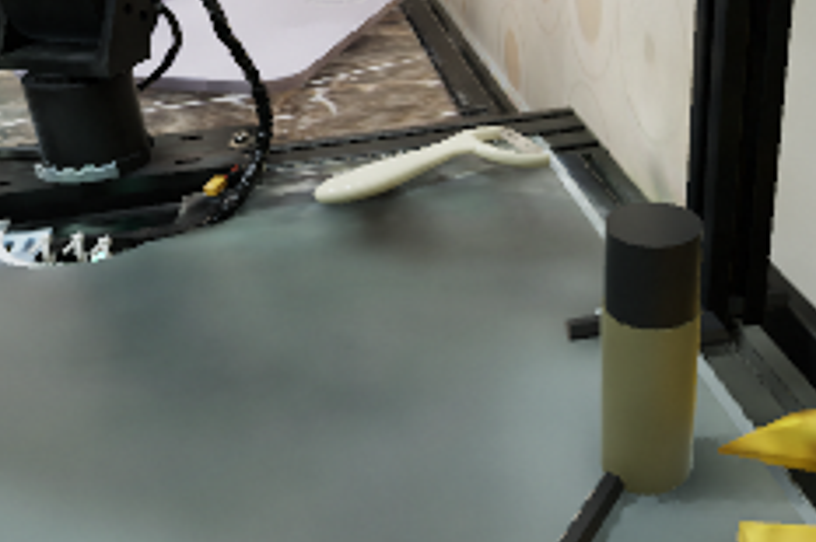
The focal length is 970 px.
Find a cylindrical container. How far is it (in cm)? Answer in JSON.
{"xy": [656, 326], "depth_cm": 31.6}
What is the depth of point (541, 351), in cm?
43.3
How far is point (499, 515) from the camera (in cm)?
34.4
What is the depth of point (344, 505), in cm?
35.2
